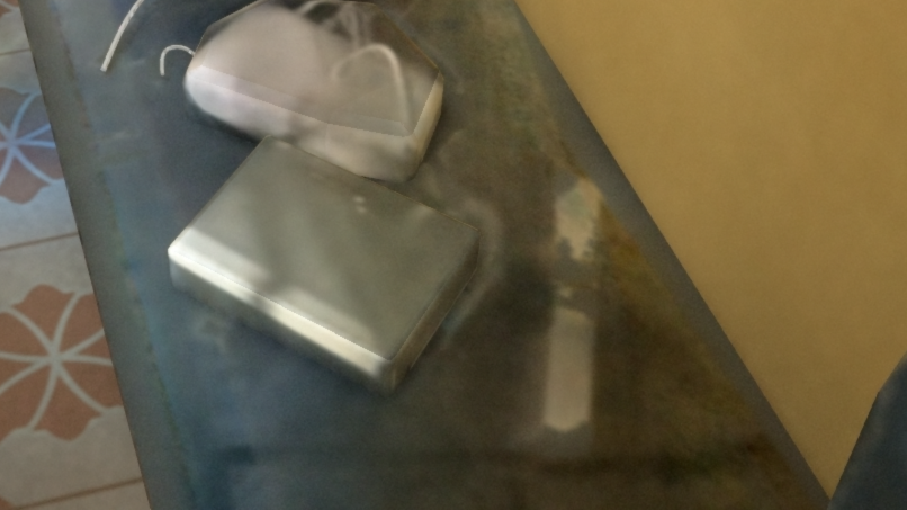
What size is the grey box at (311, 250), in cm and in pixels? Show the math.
True size ≈ 17.0 cm
Edge pixels: (211, 198), (443, 320)
Apparent size = √((443 - 211)² + (320 - 198)²) = 262 px
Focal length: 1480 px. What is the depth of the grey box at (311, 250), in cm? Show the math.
Distance from the camera = focal length × true size / apparent size = 1480 × 17.0 / 262 = 96.0 cm
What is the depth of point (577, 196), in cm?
102.1
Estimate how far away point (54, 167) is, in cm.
162.1
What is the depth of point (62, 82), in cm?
112.1
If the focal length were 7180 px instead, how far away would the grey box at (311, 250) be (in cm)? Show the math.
Distance from the camera = focal length × true size / apparent size = 7180 × 17.0 / 262 = 465.9 cm
